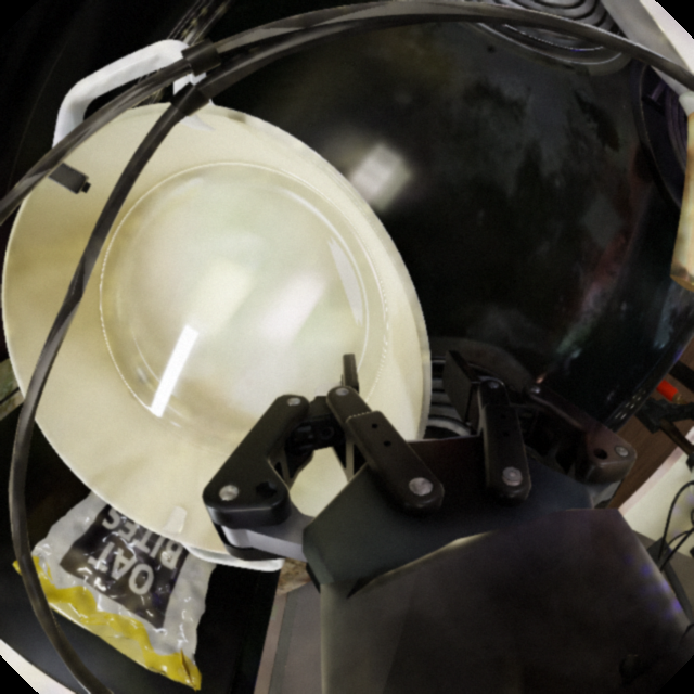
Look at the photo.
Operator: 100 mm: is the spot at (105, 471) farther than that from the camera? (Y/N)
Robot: Y
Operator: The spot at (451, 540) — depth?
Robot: about 61 mm
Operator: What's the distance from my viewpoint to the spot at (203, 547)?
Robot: about 169 mm
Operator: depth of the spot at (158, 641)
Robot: about 176 mm
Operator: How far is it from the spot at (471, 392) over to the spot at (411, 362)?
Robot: about 30 mm
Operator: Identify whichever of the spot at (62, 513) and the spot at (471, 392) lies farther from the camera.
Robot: the spot at (62, 513)
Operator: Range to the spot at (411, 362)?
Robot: about 133 mm
